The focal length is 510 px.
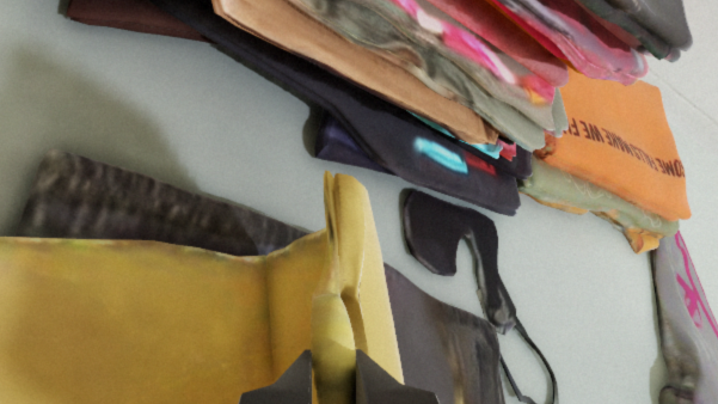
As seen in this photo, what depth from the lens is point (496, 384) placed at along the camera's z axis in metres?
0.35

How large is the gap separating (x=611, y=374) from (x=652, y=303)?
0.508 ft

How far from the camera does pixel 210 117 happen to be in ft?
0.95

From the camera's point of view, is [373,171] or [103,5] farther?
[373,171]

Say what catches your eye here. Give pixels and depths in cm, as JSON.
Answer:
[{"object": "peach shirt", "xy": [259, 13], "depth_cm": 22.8}, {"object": "folded dark navy garment", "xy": [450, 171], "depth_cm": 37.8}, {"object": "gray folded garment", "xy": [699, 378], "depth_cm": 51.1}]

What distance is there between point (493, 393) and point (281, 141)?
0.22 m

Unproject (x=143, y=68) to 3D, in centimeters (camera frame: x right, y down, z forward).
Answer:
(-11.9, -7.2, 27.2)

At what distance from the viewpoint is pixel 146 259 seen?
20.5cm

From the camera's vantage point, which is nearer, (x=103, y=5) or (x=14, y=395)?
(x=14, y=395)

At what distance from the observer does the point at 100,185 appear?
21.4 cm

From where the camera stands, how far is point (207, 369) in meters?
0.20

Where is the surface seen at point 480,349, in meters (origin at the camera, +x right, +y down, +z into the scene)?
(0.081, 0.100, 0.346)

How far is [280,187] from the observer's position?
30.3 centimetres

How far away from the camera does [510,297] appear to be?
0.41 meters

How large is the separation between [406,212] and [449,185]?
0.04m

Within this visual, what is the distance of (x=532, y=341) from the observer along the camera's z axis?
0.40 metres

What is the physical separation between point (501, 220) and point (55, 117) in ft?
1.13
